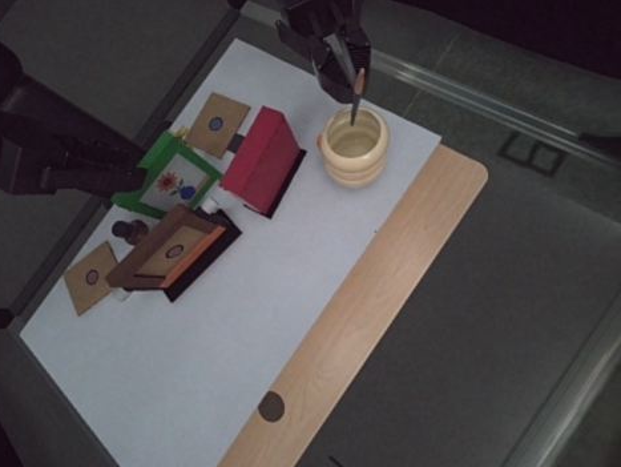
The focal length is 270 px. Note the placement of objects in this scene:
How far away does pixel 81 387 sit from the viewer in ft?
1.681

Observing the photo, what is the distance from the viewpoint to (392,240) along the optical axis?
476mm

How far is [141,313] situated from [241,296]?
0.695ft

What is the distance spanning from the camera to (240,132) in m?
0.552

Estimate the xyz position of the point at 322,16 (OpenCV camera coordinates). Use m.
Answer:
(0.013, -0.245, 0.305)

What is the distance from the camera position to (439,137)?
472 millimetres

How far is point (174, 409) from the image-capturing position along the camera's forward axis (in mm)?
470

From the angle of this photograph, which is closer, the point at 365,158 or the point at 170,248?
the point at 365,158

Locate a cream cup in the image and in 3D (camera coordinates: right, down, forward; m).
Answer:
(367, 158), at (0.081, -0.107, 0.387)

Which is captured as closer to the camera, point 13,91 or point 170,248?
point 170,248

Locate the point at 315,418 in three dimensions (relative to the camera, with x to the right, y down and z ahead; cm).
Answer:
(0.8, 30.4, 44.6)

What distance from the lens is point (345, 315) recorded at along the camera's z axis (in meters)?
0.467

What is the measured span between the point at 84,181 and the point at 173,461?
18.65 inches

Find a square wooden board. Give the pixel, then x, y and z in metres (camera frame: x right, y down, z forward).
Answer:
(91,281), at (-0.457, 0.099, 0.547)

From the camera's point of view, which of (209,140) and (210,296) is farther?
(209,140)

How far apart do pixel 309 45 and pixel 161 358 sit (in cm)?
55.2

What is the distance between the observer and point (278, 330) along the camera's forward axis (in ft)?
1.515

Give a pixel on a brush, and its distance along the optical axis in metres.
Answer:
[359,79], 0.241 metres

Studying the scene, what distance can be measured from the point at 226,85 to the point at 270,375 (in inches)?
23.10

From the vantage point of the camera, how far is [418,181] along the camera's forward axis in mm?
487

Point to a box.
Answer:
(259, 174)
